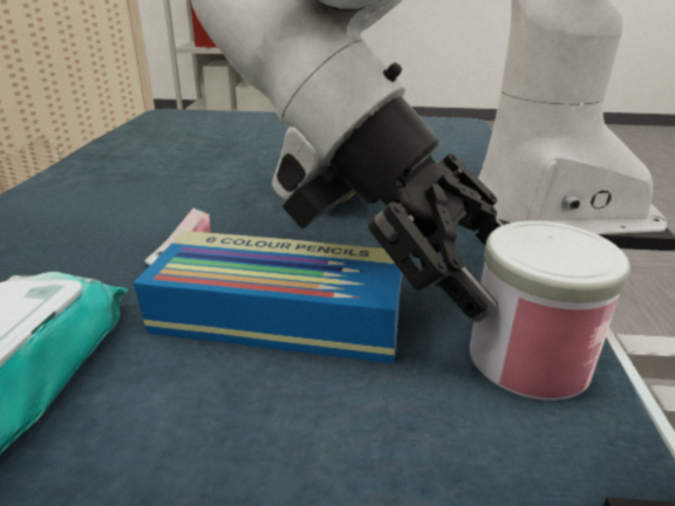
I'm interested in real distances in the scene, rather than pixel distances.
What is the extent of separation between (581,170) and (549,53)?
5.10 inches

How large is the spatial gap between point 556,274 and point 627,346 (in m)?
0.215

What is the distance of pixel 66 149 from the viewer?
4.302 feet

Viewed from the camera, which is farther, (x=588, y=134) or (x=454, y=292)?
(x=588, y=134)

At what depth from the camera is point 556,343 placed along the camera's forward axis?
347mm

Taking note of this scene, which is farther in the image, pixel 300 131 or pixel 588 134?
pixel 588 134

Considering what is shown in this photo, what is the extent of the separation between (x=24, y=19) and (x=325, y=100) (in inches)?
44.32

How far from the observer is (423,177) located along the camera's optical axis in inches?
15.48

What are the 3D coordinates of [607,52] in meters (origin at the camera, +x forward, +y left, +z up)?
(0.519, -0.271, 0.202)

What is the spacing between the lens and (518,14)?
1.765 ft

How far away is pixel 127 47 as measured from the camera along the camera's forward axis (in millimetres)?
1384

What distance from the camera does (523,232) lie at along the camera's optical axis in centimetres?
38.5

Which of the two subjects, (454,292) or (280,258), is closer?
(454,292)

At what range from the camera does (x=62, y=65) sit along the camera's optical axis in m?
1.245

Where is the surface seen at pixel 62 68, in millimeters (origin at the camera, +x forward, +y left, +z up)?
(1248, 672, 451)

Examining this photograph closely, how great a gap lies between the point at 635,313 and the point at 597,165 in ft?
4.723

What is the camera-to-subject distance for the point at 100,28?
4.276 ft

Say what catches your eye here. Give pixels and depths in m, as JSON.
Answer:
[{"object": "round can", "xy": [551, 344], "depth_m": 0.348}, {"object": "blue box", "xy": [277, 296], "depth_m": 0.395}]
